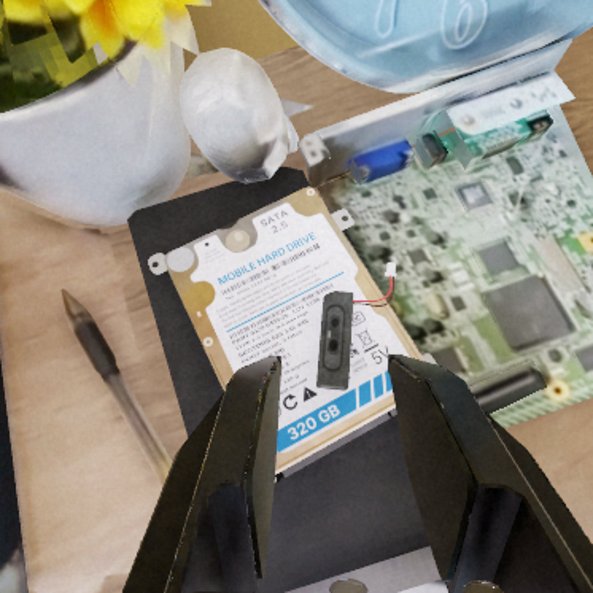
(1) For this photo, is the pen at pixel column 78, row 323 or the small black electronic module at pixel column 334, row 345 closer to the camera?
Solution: The small black electronic module.
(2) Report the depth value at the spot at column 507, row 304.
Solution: Approximately 17.7 centimetres.
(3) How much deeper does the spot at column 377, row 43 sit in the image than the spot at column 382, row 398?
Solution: Approximately 5.2 centimetres.
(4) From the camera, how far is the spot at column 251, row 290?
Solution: Approximately 14.9 centimetres.
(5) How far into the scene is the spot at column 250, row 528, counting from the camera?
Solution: Approximately 5.9 centimetres.
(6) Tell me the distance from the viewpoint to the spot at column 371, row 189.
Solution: Approximately 20.3 centimetres.
